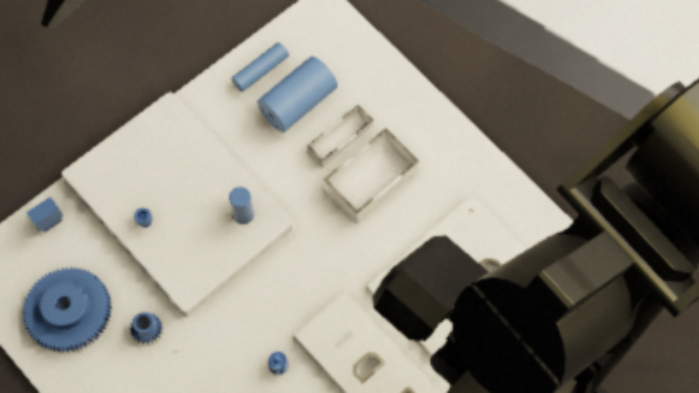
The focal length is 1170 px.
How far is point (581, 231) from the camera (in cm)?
51.6
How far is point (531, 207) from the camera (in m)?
0.923
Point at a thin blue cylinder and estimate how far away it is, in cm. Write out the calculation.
Pixel: (260, 69)
Edge pixels: (235, 86), (285, 47)
Size in the image = sqrt((285 - 235)^2 + (86 - 47)^2) = 63 px
Real size: about 5.2 cm
Depth = focal length * real size / size in the image = 1170 * 5.2 / 63 = 96.6 cm
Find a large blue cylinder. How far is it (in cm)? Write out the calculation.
Pixel: (314, 88)
Edge pixels: (267, 119), (328, 68)
Size in the image = sqrt((328 - 267)^2 + (119 - 68)^2) = 80 px
Real size: about 6.4 cm
Depth = focal length * real size / size in the image = 1170 * 6.4 / 80 = 93.6 cm
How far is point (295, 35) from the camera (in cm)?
97.0
